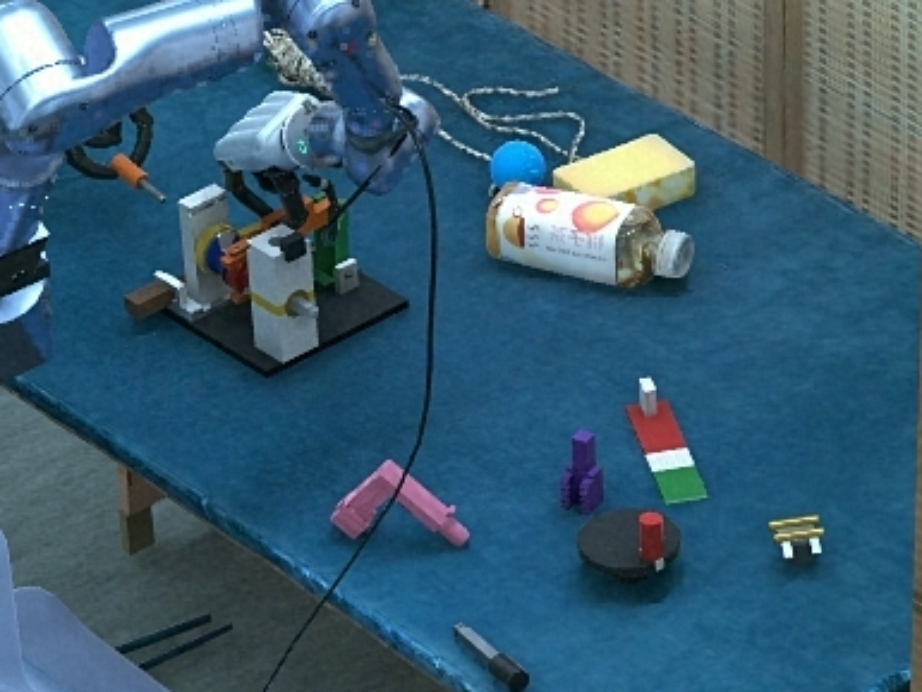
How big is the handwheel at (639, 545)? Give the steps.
Real size ≈ 8.2 cm
Endpoints: (577, 545), (679, 545)
Size in the image = 679 - 577 = 102 px
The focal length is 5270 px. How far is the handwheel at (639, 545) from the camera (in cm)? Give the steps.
Distance = focal length * real size / size in the image = 5270 * 8.2 / 102 = 423.7 cm
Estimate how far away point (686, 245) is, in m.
4.585
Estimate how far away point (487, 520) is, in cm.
433.8
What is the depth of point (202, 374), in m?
4.549
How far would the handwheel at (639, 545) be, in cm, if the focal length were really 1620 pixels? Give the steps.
Distance = focal length * real size / size in the image = 1620 * 8.2 / 102 = 130.2 cm
